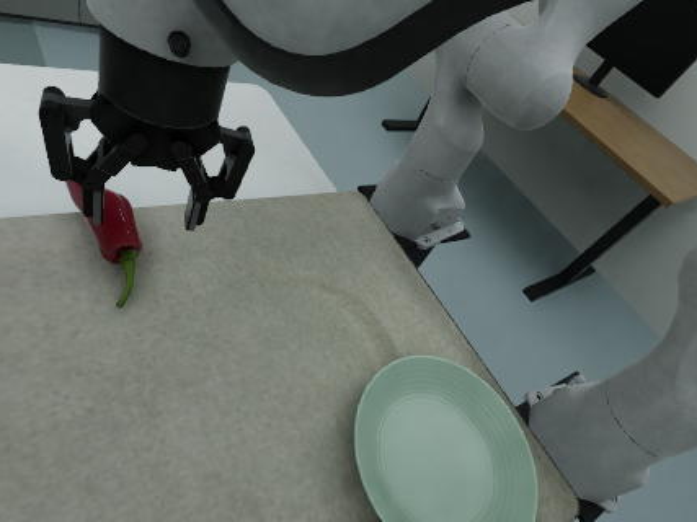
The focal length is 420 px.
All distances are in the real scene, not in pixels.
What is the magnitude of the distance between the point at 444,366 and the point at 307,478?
186mm

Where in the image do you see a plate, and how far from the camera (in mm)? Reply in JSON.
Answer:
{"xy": [428, 413], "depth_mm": 446}

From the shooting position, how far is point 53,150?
290mm

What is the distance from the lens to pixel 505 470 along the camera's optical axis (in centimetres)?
42.6

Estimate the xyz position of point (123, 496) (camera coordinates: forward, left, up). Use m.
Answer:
(0.315, 0.165, -0.173)

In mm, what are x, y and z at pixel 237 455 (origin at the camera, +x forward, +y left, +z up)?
(360, 93, -165)

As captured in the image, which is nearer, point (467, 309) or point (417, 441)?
point (417, 441)

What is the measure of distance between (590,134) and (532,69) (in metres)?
1.277

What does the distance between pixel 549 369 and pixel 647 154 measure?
97.3 centimetres

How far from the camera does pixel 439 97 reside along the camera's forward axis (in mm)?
670

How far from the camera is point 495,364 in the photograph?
5.397ft

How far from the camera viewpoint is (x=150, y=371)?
37.9 cm

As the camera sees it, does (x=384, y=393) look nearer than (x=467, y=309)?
Yes

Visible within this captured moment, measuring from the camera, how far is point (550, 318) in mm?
1963

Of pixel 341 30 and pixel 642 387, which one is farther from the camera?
pixel 642 387

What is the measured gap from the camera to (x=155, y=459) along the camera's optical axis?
1.108 ft

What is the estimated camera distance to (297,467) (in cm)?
37.1

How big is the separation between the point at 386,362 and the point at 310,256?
0.163 meters
